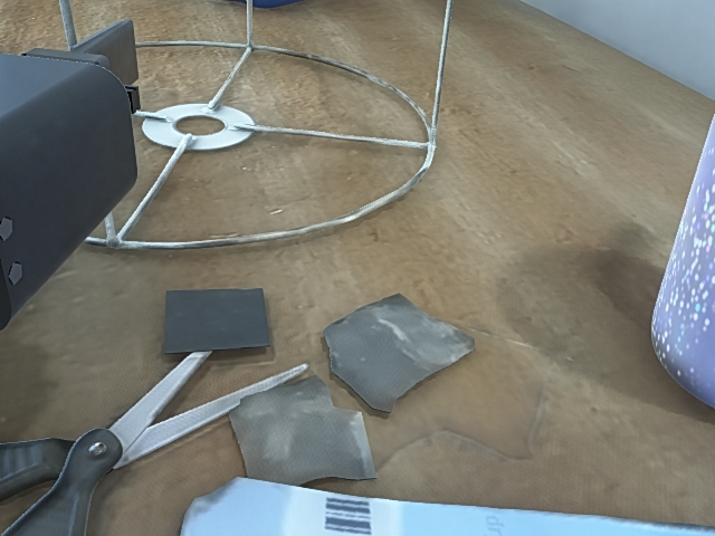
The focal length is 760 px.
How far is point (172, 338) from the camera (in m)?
0.324
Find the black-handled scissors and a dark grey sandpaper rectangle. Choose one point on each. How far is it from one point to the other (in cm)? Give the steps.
Black-handled scissors: at (111, 449), depth: about 27.0 cm
Dark grey sandpaper rectangle: at (227, 325), depth: about 33.5 cm
Gap in the image plane: about 4.9 cm
Depth gap = 33.5 - 27.0 = 6.5 cm
Total distance = sqrt(gap in the image plane^2 + depth gap^2) = sqrt(4.9^2 + 6.5^2) = 8.1 cm
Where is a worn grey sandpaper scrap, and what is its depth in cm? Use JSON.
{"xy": [378, 337], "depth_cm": 33.4}
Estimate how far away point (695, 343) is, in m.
0.306
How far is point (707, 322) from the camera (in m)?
0.298
